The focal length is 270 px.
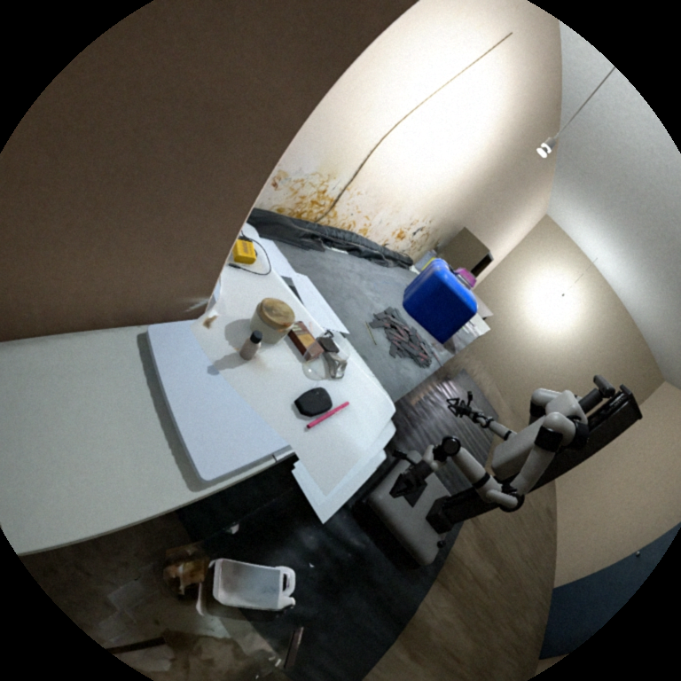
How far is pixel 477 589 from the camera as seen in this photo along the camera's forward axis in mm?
1007

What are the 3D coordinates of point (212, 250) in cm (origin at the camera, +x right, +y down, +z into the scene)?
(-17.5, -12.3, 32.3)

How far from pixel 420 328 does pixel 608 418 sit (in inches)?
33.14

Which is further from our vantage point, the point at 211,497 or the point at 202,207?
the point at 211,497

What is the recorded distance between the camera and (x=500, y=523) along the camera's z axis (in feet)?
5.173

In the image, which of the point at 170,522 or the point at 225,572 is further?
the point at 170,522

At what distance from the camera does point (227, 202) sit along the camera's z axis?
277 millimetres

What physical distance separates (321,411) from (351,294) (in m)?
0.518

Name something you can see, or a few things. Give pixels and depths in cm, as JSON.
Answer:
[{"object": "blue plastic container", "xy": [429, 305], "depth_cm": 101.6}, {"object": "white plastic jug", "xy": [233, 583], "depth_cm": 53.3}]

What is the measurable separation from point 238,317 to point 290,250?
0.436 meters

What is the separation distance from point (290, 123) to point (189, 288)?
0.266 m

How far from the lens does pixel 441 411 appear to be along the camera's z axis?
2.157m

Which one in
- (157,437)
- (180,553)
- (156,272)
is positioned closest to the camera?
(157,437)

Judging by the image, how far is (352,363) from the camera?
22.01 inches

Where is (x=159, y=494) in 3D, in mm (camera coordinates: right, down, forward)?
(-201, 171, 214)

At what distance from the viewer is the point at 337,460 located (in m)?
0.382

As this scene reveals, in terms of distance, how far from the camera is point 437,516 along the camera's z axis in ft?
3.220

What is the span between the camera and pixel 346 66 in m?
0.189
